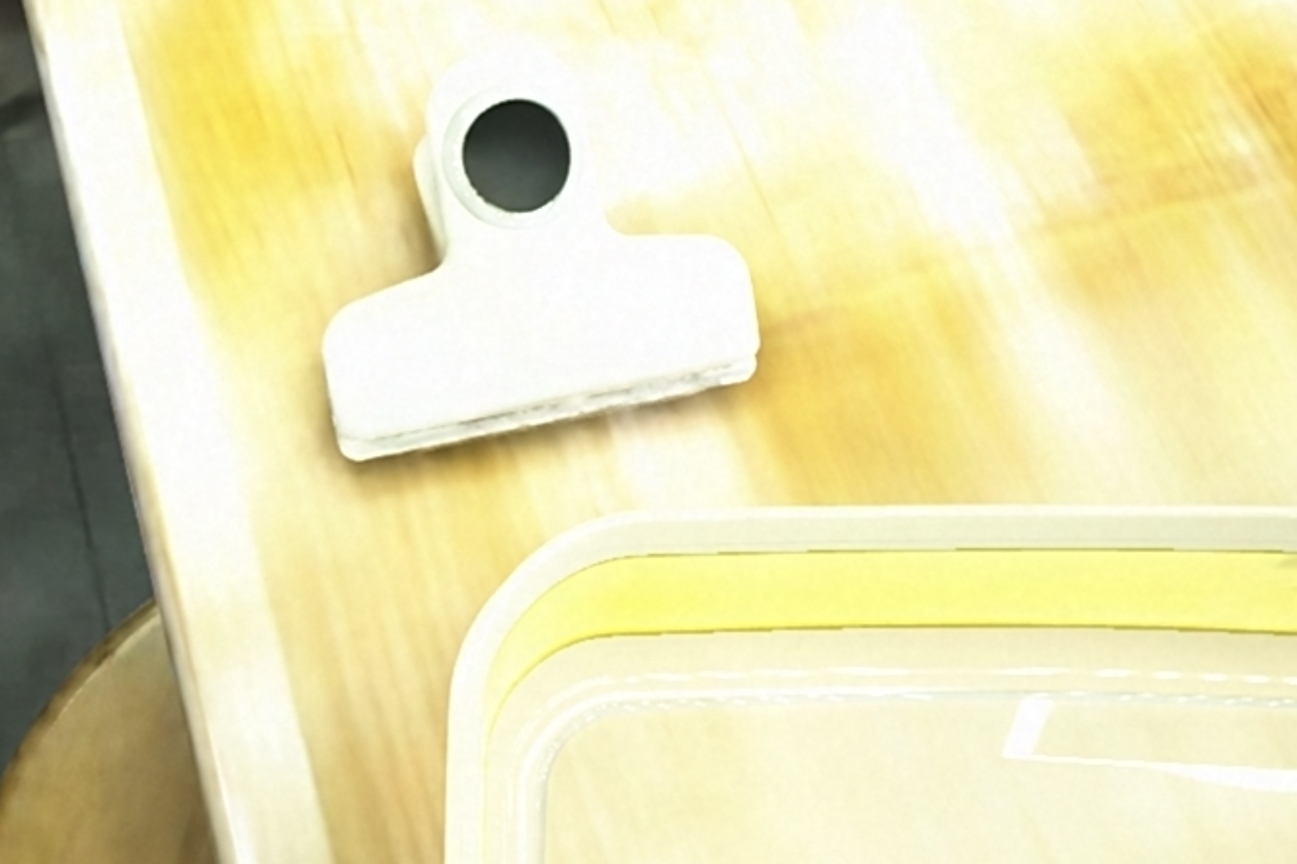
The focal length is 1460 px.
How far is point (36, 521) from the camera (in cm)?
128.6
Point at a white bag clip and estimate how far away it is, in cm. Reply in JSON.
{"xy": [445, 377], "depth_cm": 28.6}
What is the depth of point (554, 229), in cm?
28.6
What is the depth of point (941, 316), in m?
0.33
